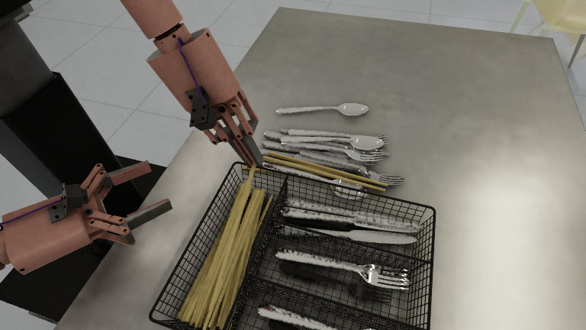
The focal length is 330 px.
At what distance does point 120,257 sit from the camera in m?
0.505

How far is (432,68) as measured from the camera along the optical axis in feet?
2.604

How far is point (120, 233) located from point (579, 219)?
681 millimetres

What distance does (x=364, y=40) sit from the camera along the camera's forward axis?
0.882 m

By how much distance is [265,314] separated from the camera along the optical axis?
43.8 cm

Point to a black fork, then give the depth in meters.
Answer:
(295, 270), 0.475 meters

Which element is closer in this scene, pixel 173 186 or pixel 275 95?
pixel 173 186

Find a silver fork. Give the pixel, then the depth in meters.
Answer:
(373,176), 0.578 meters

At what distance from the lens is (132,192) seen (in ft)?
3.041

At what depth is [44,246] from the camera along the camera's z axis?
16.01 inches

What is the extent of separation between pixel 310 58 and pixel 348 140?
1.027 ft

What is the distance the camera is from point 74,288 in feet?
3.167

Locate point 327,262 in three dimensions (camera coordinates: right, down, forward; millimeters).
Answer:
(49, 138, 472)

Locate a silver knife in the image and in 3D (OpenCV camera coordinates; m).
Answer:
(286,213), at (-0.010, 0.077, 0.532)

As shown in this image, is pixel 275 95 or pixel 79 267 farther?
pixel 79 267

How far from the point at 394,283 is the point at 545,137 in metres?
0.447

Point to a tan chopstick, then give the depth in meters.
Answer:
(249,179), 0.490 meters

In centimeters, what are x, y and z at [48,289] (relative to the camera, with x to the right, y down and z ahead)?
(-70.9, 36.2, 96.5)

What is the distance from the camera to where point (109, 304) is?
46.1 centimetres

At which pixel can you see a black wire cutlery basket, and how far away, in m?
(296, 291), 0.415 m

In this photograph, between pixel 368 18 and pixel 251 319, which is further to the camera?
pixel 368 18

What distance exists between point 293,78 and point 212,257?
0.465m
